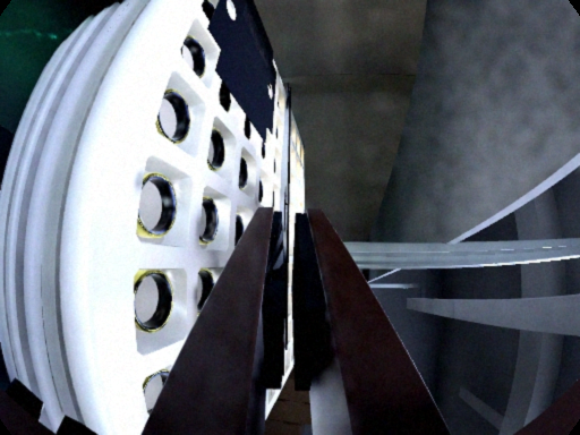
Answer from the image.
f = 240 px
[request] Quick one: point x=276, y=163 nearer the lens than the black notched sheet at x=239, y=68? Format: JSON
[reply] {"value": false}
[request] Do you think the stacked trays at x=67, y=71 or point x=383, y=6 is closer to the camera? Format: JSON
[reply] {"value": "stacked trays at x=67, y=71"}
[request] What distance is point x=212, y=245 from the camera at (inches)? Format: JSON
[reply] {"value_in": 4.8}
[request] Estimate how far from the lens point x=457, y=64 is. Answer in inches. Format: JSON
[reply] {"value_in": 9.9}
[request] Let me know the depth of point x=474, y=230. Answer in inches. Format: JSON
[reply] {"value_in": 10.9}
